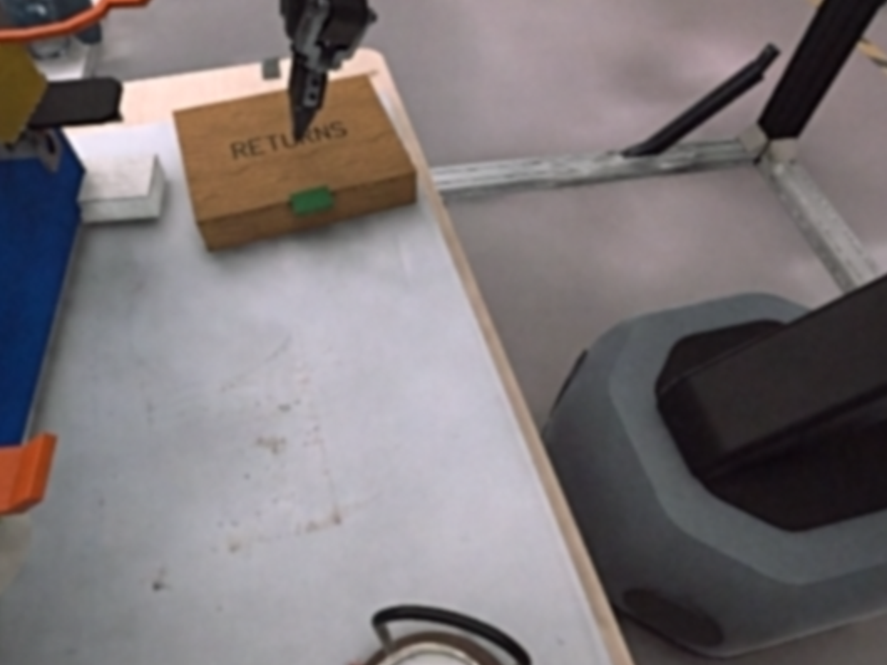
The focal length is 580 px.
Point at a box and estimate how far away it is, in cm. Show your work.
Location: (348, 144)
Edges: (187, 182), (399, 135)
Apparent size = sqrt((399 - 187)^2 + (182 - 135)^2) = 217 px
True size ≈ 19.5 cm
Distance = focal length * true size / apparent size = 580 * 19.5 / 217 = 52.1 cm
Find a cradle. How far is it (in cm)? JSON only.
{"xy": [12, 104], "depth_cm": 33.5}
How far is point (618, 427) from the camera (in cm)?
81.7
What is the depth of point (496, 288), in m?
1.319
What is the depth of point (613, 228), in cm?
141.7
